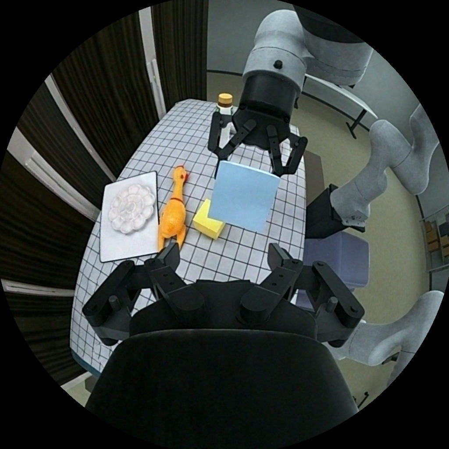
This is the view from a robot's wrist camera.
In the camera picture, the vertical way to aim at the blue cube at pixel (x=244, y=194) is up.
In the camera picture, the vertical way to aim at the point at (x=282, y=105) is up.
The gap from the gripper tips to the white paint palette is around 44.7 cm.
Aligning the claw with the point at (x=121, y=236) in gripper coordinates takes 32.6 cm left and 8.5 cm down.
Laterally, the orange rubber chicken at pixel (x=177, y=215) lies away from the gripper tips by 12.5 cm left.
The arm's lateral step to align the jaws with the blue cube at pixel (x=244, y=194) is 2.3 cm right.
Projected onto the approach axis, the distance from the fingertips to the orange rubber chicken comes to 26.4 cm.
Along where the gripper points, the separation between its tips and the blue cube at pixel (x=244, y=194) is 3.9 cm.
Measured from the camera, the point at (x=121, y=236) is 43.1 cm away.
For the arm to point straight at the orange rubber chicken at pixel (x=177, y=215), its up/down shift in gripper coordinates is 1.9 cm down.
